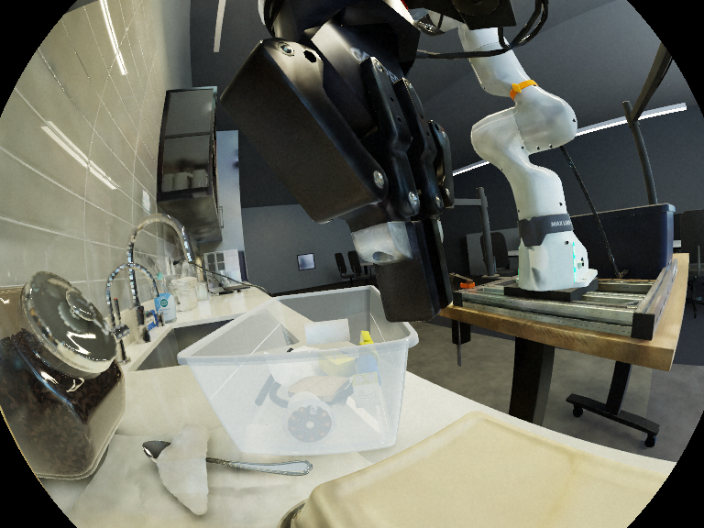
Q1. Which is the more faraway one, the large faucet spout at [184, 234] or the metal spoon at [303, 469]?
A1. The large faucet spout

Q2. How far is the metal spoon at [303, 469] to the clear plastic bin at [279, 416]?
A2. Approximately 55 millimeters

Q3. how far away is the clear plastic bin at [279, 416] from the camera in this shot
A3. Approximately 185 millimeters

Q4. how far away is pixel [537, 93] from the camera in this shot
A4. Approximately 345 millimeters

Q5. Pixel [445, 420] is how far from pixel [537, 93]?
A5. Approximately 574 millimeters

Q6. Compare the depth of pixel [379, 506] and pixel [195, 286]; which is closer to the camera?
A6. Pixel [379, 506]

Q7. How far back from the lens is pixel [292, 134]?
A7. Approximately 65 millimeters

Q8. Could you check if pixel [544, 138] is closer to the camera than 250 millimeters? True or false?
A8. False

